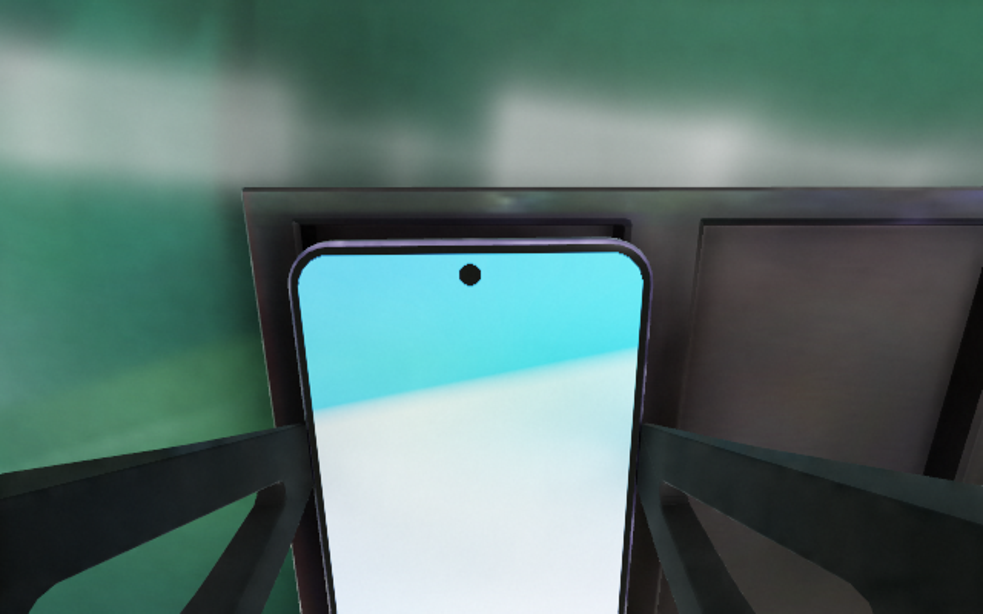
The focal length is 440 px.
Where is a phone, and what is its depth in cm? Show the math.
Position in the image: (486, 475)
Edge pixels: (306, 425), (641, 425)
Apparent size = 641 - 306 = 335 px
True size ≈ 7.4 cm
Distance = focal length × true size / apparent size = 440 × 7.4 / 335 = 9.7 cm
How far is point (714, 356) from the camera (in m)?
0.12
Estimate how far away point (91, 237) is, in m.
0.13
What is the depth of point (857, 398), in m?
0.13
